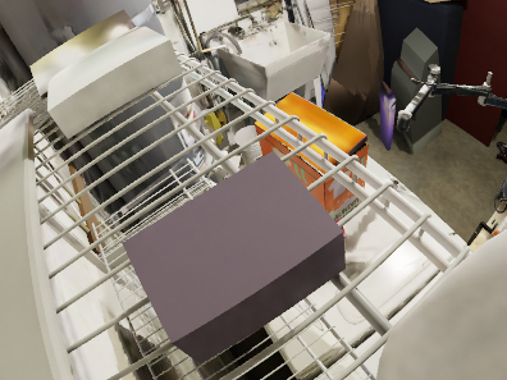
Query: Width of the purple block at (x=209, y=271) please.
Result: approximately 0.070 m
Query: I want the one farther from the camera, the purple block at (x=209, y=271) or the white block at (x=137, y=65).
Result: the white block
